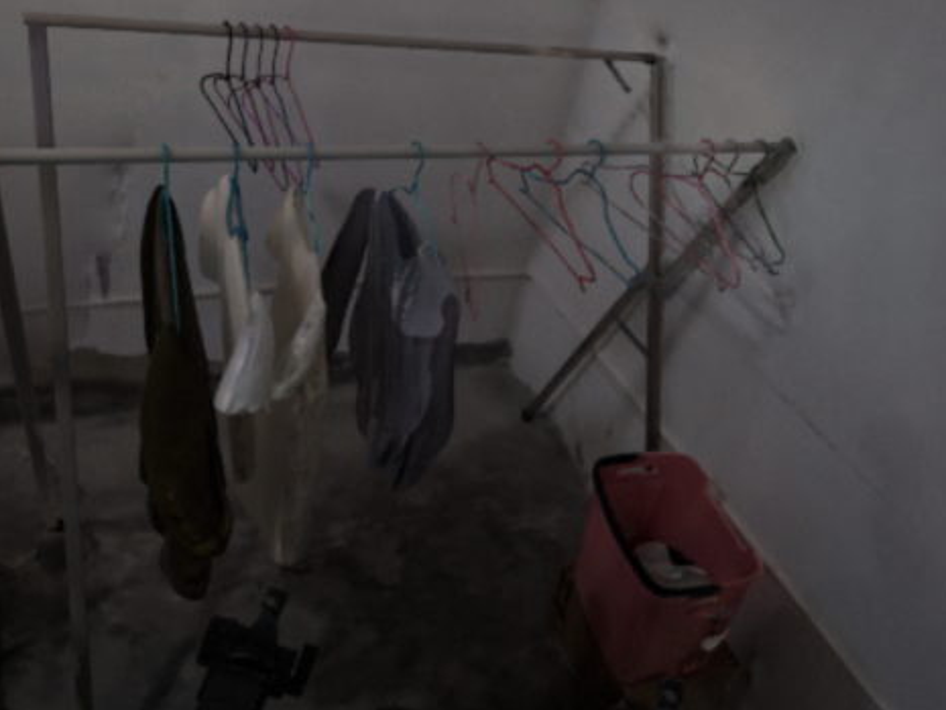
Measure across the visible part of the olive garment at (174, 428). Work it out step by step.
Real size ~ 62.6 cm
Edge pixels: (142, 233), (203, 597)
Size in the image = sqrt((203 - 142)**2 + (597 - 233)**2) = 369 px
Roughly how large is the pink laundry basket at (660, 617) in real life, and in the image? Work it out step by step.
Real size ~ 50.1 cm
Edge pixels: (606, 455), (707, 657)
Size in the image = sqrt((707 - 606)**2 + (657 - 455)**2) = 226 px
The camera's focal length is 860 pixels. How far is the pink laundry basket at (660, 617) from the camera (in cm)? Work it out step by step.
Distance = focal length * real size / size in the image = 860 * 50.1 / 226 = 190.6 cm
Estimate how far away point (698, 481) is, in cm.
204.8
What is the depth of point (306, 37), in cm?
165.6
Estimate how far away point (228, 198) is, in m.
1.315
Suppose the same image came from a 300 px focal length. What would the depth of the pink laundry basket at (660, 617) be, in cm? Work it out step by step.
Distance = focal length * real size / size in the image = 300 * 50.1 / 226 = 66.5 cm
